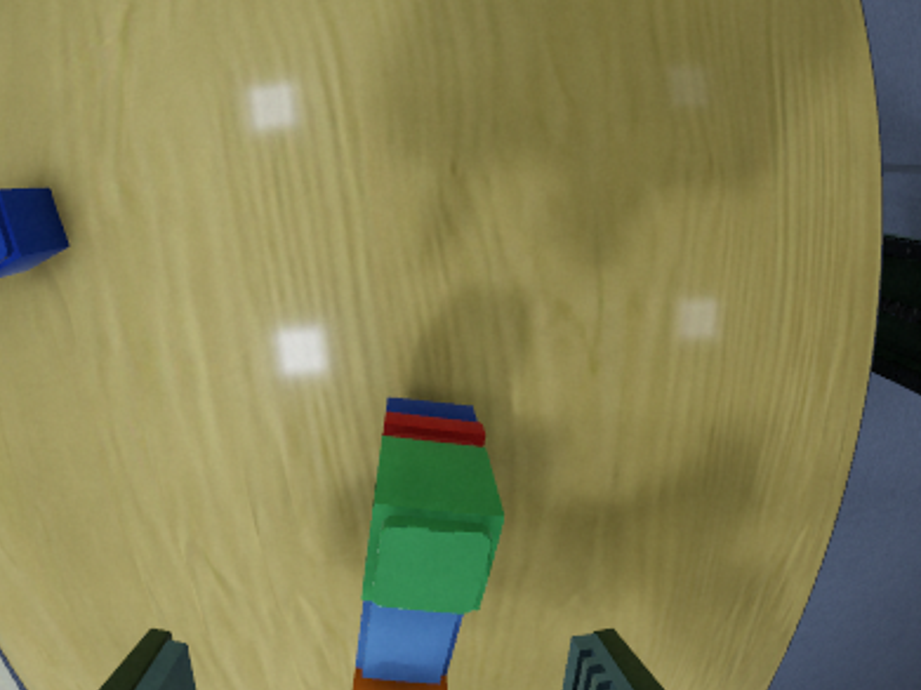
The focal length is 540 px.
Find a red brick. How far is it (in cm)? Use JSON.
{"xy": [448, 434], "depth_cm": 16.5}
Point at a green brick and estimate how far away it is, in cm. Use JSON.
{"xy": [422, 540], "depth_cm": 12.0}
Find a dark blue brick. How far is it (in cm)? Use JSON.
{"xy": [27, 229], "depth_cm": 20.0}
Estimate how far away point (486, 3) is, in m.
0.20
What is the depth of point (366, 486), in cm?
25.1
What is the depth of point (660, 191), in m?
0.21
